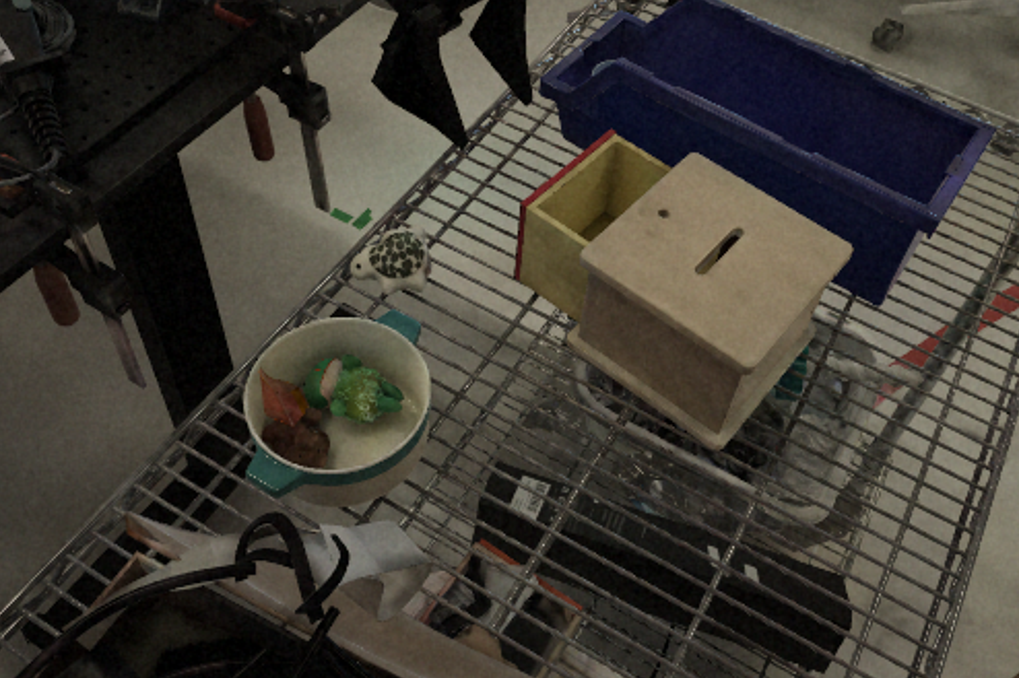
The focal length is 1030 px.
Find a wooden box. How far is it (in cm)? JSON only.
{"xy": [628, 260], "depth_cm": 73.7}
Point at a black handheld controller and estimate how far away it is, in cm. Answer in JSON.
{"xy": [7, 38], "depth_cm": 85.6}
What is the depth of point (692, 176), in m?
0.800
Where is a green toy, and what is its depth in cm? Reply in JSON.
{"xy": [366, 402], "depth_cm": 73.3}
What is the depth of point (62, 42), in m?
0.897
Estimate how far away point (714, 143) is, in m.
0.846
